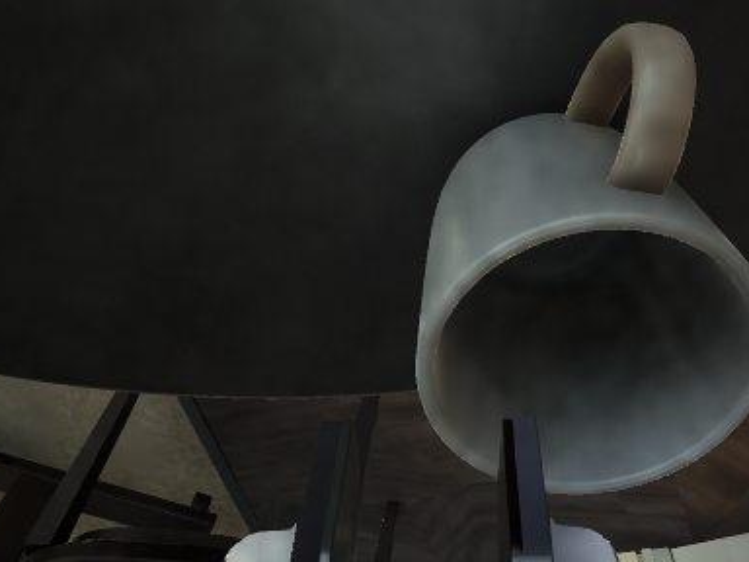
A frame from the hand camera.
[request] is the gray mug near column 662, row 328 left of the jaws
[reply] No
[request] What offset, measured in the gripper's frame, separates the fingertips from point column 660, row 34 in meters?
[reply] Right 0.055 m, up 0.078 m, forward 0.057 m
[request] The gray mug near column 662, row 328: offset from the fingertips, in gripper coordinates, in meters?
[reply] Right 0.076 m, down 0.017 m, forward 0.074 m
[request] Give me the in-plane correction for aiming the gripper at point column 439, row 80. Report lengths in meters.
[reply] Right 0.003 m, up 0.050 m
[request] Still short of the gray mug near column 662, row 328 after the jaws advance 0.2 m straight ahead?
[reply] No
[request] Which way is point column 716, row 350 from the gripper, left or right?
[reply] Right
